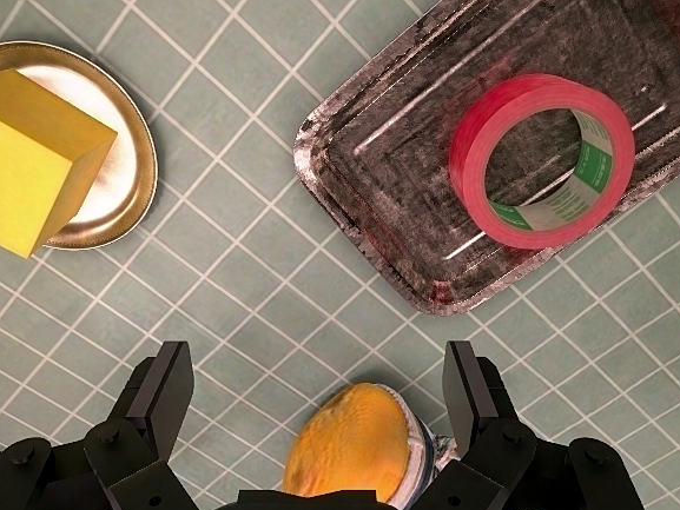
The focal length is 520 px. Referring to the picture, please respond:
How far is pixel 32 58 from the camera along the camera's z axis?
0.32 meters

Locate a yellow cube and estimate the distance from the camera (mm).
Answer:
(20,192), 286 mm

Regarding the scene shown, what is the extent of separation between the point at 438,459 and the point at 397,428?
0.04m

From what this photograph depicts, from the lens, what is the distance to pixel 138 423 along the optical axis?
0.448 feet

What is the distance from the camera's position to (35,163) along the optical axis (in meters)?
0.28

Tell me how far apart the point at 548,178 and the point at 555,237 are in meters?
0.05

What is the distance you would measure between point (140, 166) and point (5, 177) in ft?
0.28

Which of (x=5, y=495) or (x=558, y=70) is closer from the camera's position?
(x=5, y=495)

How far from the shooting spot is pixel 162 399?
0.14 meters

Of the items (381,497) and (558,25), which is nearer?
(558,25)

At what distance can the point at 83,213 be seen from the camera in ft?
1.21

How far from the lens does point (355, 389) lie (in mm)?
412

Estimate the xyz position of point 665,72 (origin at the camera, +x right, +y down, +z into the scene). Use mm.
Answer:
(205, -115, 329)

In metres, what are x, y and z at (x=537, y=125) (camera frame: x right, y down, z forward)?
(0.131, -0.085, 0.343)

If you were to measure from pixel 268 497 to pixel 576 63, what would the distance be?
31.9 cm

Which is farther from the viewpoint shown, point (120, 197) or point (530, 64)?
point (120, 197)

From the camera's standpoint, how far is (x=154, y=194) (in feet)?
1.15

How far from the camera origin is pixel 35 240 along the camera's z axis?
0.981 ft

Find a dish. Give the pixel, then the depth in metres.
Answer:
(123,185), 0.359 metres

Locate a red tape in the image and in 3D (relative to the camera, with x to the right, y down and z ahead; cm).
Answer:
(608, 167), at (16.2, -5.3, 31.3)
